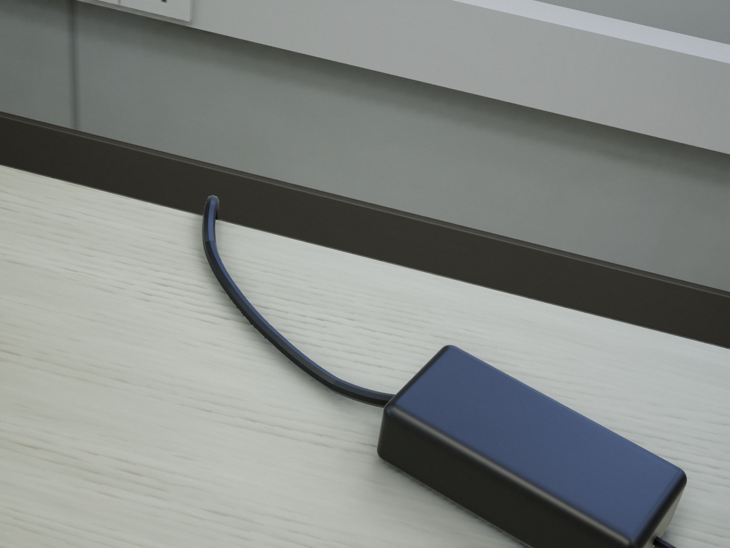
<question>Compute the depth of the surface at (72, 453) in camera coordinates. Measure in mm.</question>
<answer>It's 529 millimetres away.</answer>
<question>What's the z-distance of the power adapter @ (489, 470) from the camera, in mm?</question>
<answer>Approximately 508 millimetres.</answer>
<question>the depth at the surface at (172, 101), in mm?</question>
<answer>Its depth is about 1725 millimetres.</answer>
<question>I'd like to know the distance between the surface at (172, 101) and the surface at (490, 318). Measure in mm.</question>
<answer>Straight line: 1174 millimetres.</answer>
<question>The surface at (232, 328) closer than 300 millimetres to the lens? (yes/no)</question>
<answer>No</answer>
